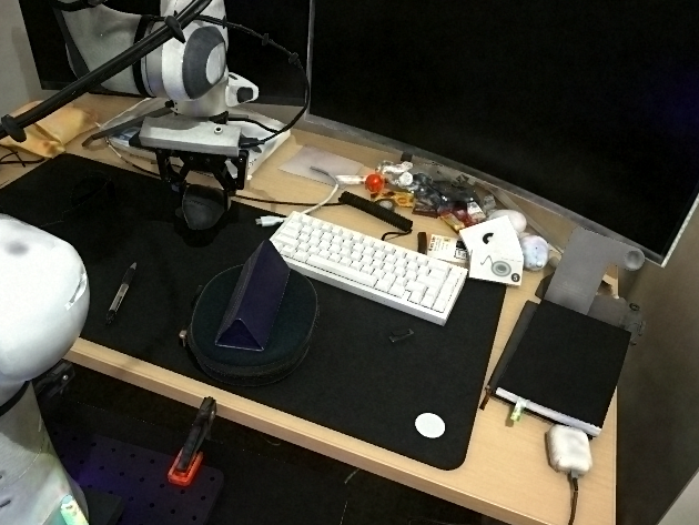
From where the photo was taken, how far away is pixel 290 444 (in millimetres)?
1633

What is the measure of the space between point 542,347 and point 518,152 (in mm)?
352

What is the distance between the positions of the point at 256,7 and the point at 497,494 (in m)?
0.908

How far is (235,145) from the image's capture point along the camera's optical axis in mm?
838

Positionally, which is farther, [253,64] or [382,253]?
[253,64]

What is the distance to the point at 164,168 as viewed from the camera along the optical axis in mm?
967

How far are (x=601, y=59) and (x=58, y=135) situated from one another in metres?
1.007

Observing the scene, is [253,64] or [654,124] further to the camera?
[253,64]

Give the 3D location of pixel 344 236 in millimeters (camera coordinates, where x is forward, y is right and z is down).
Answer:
(1034, -8, -43)

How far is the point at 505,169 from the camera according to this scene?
1.081 m

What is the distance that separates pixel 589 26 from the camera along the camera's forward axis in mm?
890

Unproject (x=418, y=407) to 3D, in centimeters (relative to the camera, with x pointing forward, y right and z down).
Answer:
(81.2, 9.1, 19.1)

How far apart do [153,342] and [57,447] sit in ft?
0.589

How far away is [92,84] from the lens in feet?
1.106

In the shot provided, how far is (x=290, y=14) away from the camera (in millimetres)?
1141

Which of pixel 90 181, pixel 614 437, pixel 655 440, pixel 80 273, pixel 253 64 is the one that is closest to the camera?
pixel 80 273

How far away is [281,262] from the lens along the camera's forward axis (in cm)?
88.1
